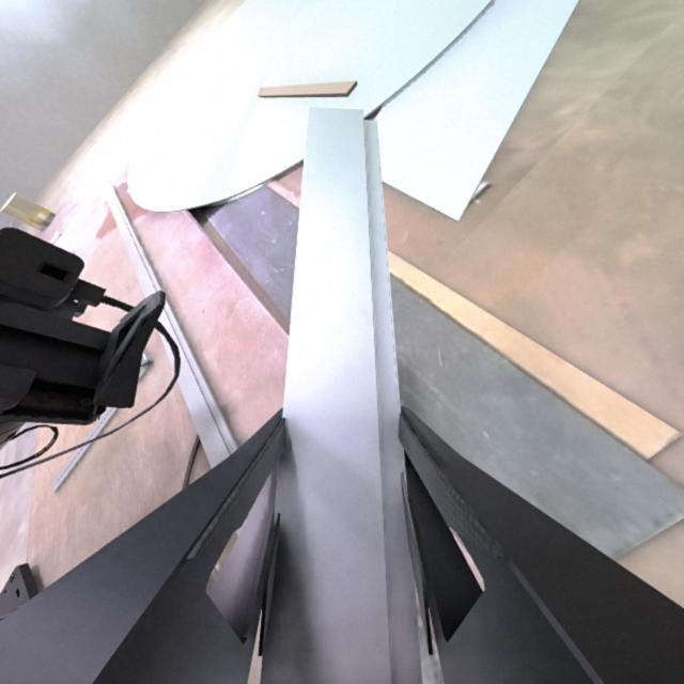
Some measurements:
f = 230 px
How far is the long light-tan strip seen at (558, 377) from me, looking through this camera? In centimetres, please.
Approximately 24.0 cm.

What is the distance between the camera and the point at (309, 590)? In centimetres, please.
6.9 cm or so.

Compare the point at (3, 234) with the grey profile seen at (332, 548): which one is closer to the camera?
I'd say the grey profile seen at (332, 548).

